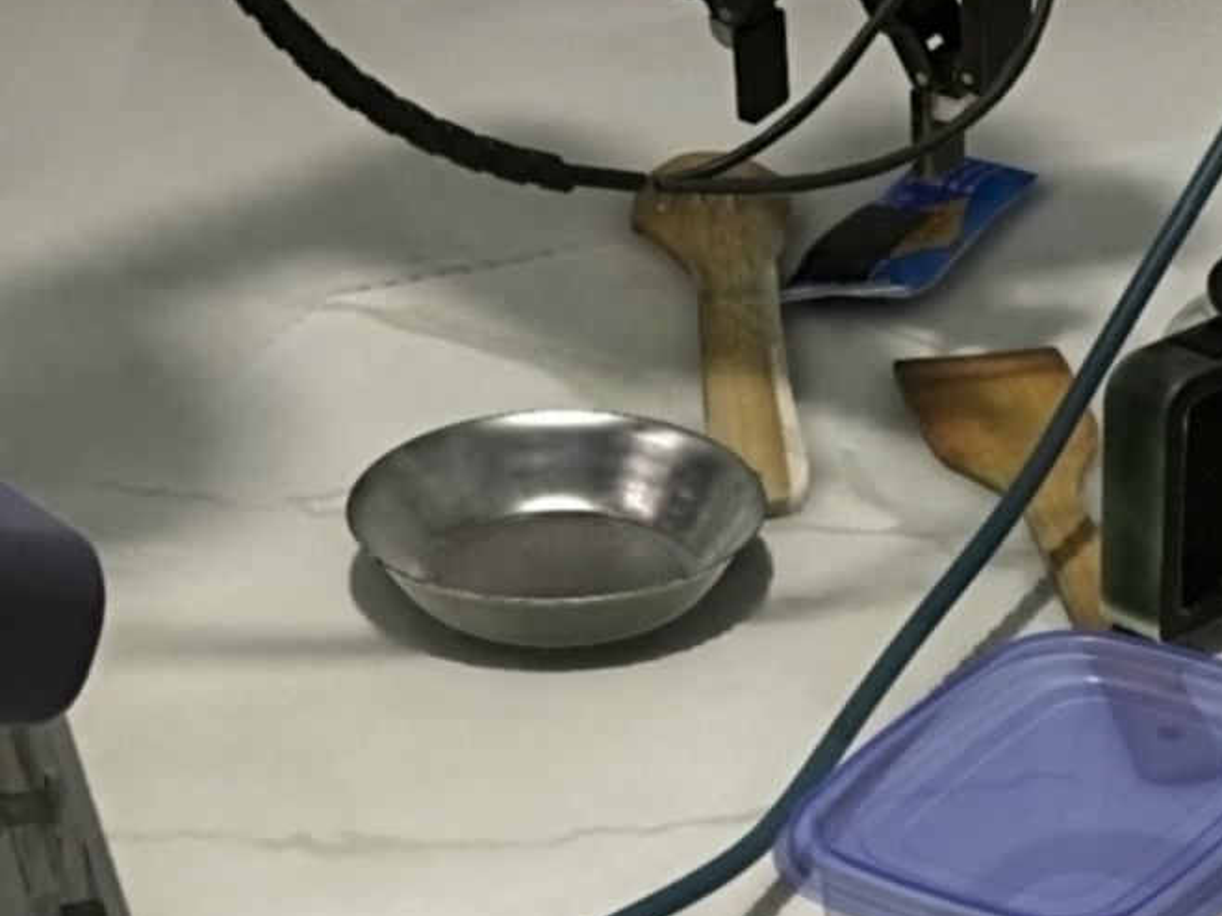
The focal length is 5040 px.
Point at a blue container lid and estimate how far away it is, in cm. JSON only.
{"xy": [1130, 813], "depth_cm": 133.8}
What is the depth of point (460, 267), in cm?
183.6
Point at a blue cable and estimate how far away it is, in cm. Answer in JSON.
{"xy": [866, 694], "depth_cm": 147.6}
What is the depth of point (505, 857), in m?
1.456
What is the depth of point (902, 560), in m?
1.619
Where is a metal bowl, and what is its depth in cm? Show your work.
Location: (570, 505)
Opposite edges: (348, 528), (759, 528)
Size in pixels = 759 - 348 = 411 px
Physical size ≈ 13.0 cm
Distance = focal length · physical size / size in pixels = 5040 · 13.0 / 411 = 159.4 cm
